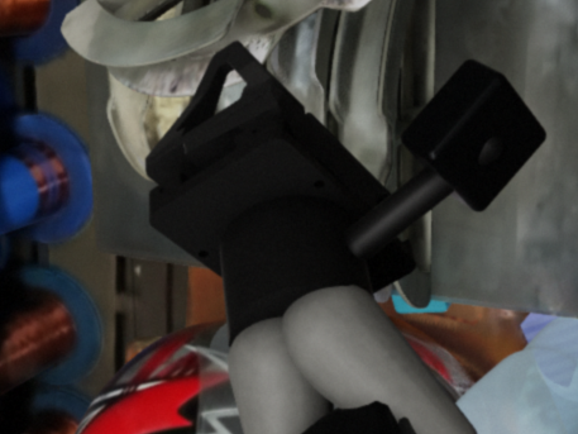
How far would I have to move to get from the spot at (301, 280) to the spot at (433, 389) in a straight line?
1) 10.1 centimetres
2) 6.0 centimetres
2
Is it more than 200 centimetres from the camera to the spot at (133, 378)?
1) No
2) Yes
1
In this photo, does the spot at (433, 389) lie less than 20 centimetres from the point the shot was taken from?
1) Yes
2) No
2
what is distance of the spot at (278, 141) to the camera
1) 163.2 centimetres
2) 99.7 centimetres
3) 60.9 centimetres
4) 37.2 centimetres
4
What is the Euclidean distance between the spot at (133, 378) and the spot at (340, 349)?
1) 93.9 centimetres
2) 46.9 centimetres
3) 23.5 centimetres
2
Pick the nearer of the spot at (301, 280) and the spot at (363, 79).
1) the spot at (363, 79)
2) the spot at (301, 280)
2
